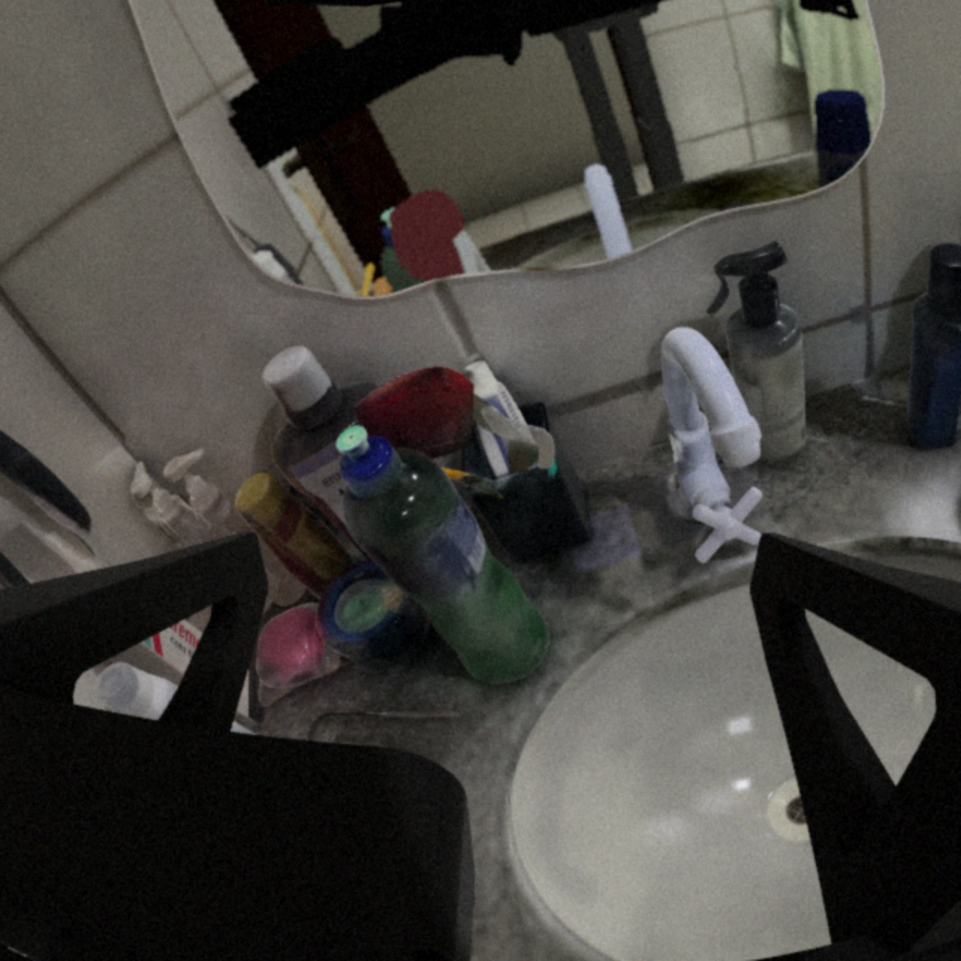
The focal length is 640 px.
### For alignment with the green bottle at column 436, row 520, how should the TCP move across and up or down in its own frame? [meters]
left: 0.038 meters / down: 0.084 meters

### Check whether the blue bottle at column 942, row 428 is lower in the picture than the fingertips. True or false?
false

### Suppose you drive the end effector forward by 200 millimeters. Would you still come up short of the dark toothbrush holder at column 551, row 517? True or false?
true

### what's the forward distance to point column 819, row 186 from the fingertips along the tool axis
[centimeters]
29.4 centimeters

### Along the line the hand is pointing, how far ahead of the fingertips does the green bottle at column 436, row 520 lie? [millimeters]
165 millimeters

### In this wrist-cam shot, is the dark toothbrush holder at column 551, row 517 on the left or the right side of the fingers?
right

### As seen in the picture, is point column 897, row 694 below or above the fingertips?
below

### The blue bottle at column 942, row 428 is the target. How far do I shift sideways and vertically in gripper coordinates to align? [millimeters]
right: 304 millimeters / down: 73 millimeters

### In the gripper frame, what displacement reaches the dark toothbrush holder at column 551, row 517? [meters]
right: 0.024 meters / down: 0.150 meters / forward: 0.284 meters

